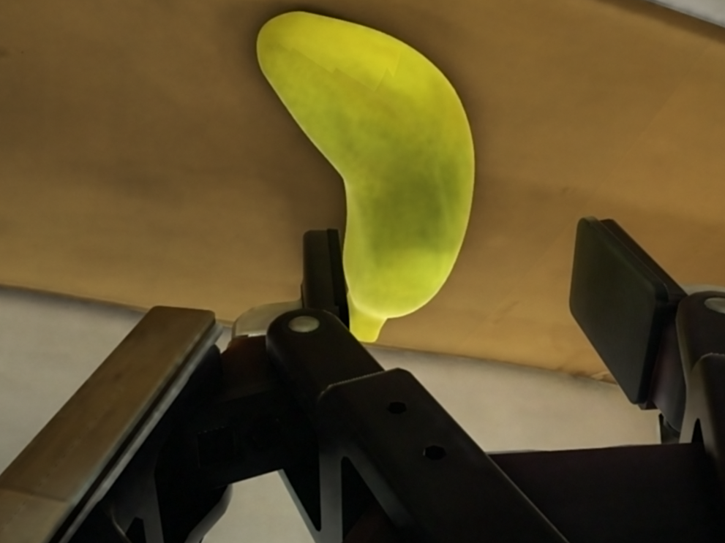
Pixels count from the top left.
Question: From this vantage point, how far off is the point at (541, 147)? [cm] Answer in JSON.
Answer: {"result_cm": 20.4}

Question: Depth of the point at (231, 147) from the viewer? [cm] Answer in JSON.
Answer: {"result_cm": 19.2}

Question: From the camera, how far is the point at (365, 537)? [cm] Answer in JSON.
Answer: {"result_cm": 8.7}

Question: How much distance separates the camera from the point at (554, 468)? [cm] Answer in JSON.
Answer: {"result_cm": 9.6}

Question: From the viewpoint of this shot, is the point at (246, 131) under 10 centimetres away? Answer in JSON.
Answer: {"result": false}

